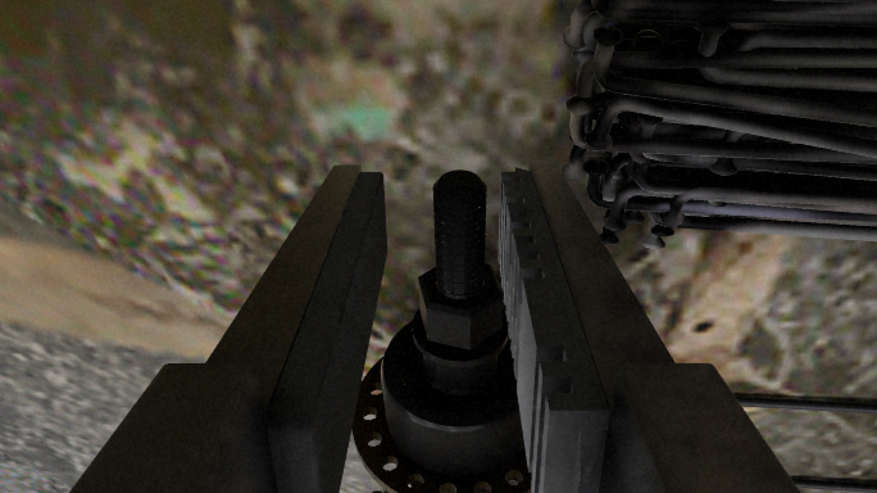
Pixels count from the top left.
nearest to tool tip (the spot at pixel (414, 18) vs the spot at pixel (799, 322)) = the spot at pixel (414, 18)
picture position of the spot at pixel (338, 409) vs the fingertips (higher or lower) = lower
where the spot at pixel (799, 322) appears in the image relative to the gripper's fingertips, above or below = below
